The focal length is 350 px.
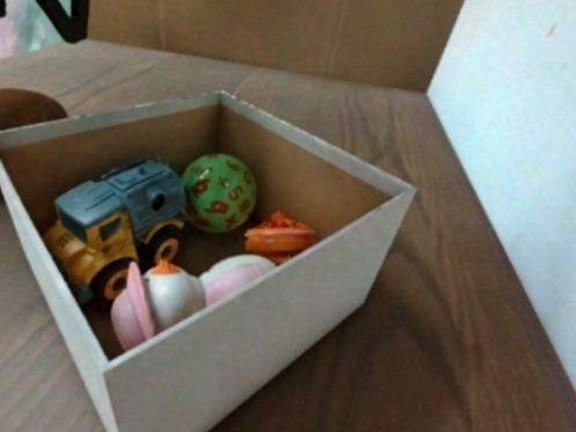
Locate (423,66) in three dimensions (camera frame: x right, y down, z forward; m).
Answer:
(0.240, -0.293, 0.725)

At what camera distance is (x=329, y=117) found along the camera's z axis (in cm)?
57.0

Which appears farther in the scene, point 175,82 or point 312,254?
point 175,82

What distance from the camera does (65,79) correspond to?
0.53m

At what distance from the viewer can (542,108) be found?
0.36 m

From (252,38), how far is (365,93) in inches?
10.34

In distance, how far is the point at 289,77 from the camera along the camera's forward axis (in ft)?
2.37

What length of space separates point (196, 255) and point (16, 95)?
0.22 metres

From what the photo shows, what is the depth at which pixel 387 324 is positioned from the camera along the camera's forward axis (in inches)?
10.41

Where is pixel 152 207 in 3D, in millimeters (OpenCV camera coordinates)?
(-99, -6, 229)

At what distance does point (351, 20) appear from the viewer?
688 mm

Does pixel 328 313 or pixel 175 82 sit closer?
pixel 328 313

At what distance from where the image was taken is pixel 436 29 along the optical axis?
686 mm

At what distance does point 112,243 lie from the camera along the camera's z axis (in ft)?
0.68

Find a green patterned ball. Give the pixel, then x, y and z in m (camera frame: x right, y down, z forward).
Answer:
(226, 181), at (-0.053, -0.027, 0.260)

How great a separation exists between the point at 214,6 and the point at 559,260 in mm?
706

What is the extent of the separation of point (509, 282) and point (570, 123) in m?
0.14
